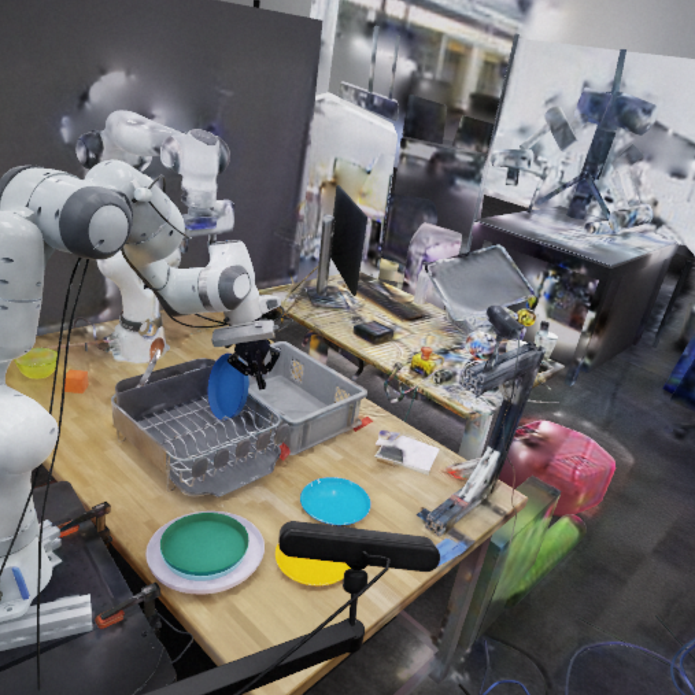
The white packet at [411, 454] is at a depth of 1.7 m.
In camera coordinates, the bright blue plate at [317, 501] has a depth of 1.5 m.
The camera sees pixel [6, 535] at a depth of 1.0 m.
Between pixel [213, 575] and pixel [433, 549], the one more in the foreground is pixel [433, 549].
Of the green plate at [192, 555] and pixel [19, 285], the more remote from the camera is the green plate at [192, 555].
